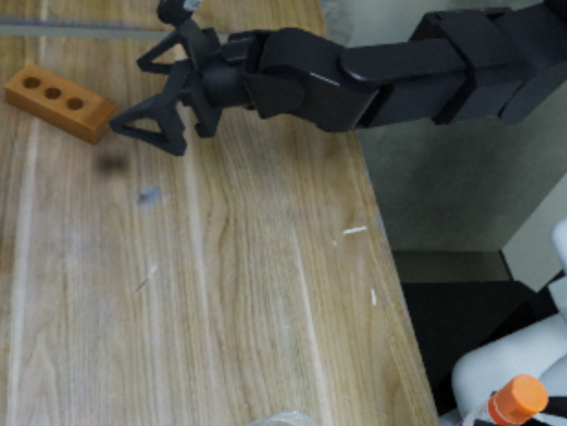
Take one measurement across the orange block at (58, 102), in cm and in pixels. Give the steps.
Physical size ≈ 5.4 cm
Endpoints: (49, 122), (69, 81)
Apparent size = sqrt((69 - 49)^2 + (122 - 81)^2) = 46 px
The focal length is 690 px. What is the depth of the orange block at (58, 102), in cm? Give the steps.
Depth = focal length * physical size / apparent size = 690 * 5.4 / 46 = 81.0 cm
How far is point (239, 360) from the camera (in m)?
0.663
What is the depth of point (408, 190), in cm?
167.2
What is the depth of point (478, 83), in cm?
70.2
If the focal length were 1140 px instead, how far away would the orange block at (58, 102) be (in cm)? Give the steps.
Depth = focal length * physical size / apparent size = 1140 * 5.4 / 46 = 133.8 cm
